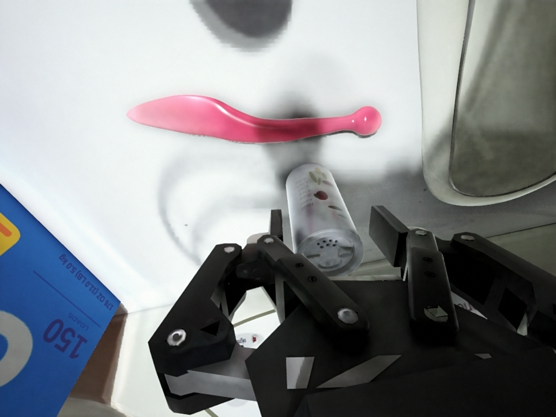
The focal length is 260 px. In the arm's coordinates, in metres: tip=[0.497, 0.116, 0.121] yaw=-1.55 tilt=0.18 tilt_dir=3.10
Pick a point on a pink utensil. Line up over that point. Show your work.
Pink utensil: at (151, 114)
Spot straight below the gripper: (313, 178)
Offset right in the image: about -0.120 m
Offset up in the image: about 0.058 m
Image right, in the arm's axes = (cos(yaw), sin(yaw)) = (cos(-1.55), sin(-1.55)) = (0.021, -1.000)
Image up, in the arm's axes = (-sin(yaw), cos(yaw)) = (1.000, 0.021)
Move = offset right * image right + offset up * image up = -0.120 * (0.021, -1.000) + 0.058 * (1.000, 0.021) = (0.055, 0.121) m
New position = tip + move = (0.497, 0.116) + (0.055, 0.121) = (0.552, 0.237) m
Length of the move = sqrt(0.055^2 + 0.121^2) = 0.133 m
Lined up before moving (within 0.02 m)? 0.133 >= 0.02, so no
